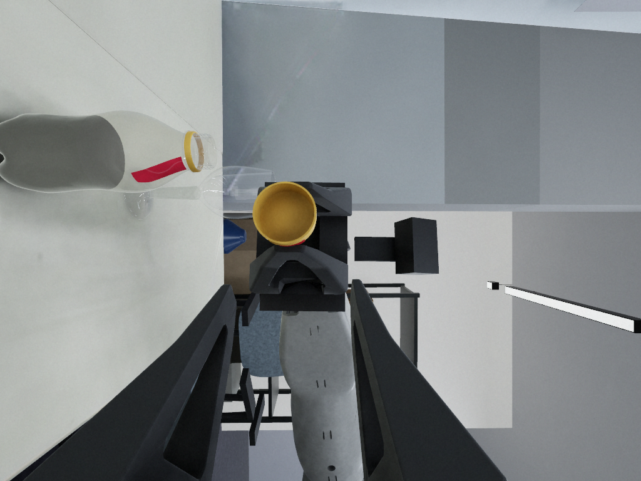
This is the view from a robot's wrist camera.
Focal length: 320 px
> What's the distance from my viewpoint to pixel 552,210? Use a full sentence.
Pixel 552,210 lies at roughly 1213 millimeters from the camera.
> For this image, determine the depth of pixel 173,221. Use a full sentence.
As far as I can tell, pixel 173,221 is 519 millimeters from the camera.
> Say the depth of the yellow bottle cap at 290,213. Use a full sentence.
Along the camera's viewing axis, the yellow bottle cap at 290,213 is 160 millimeters out.
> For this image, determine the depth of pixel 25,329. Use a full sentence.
The photo places pixel 25,329 at a depth of 258 millimeters.
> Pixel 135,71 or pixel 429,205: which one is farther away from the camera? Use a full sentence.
Comparing pixel 429,205 and pixel 135,71, the more distant object is pixel 429,205.
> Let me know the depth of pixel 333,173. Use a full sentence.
From the viewpoint of this photo, pixel 333,173 is 890 millimeters away.
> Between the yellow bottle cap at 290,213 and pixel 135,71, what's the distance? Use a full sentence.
Pixel 135,71 lies at a distance from the yellow bottle cap at 290,213 of about 396 millimeters.
